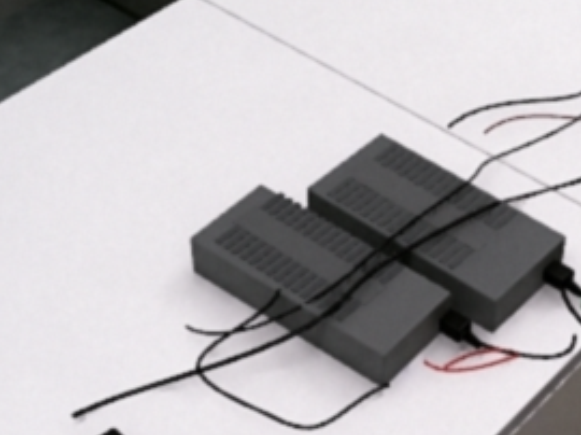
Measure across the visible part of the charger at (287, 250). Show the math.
True size ≈ 11.4 cm
Edge pixels: (253, 307), (312, 211)
Apparent size = √((312 - 253)² + (307 - 211)²) = 113 px
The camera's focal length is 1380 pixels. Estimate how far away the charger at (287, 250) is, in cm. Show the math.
Distance = focal length · true size / apparent size = 1380 · 11.4 / 113 = 139.2 cm
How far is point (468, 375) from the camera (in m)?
1.29
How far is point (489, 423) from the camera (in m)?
1.25
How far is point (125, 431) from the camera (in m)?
1.22
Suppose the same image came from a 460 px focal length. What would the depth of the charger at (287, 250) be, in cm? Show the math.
Distance = focal length · true size / apparent size = 460 · 11.4 / 113 = 46.4 cm
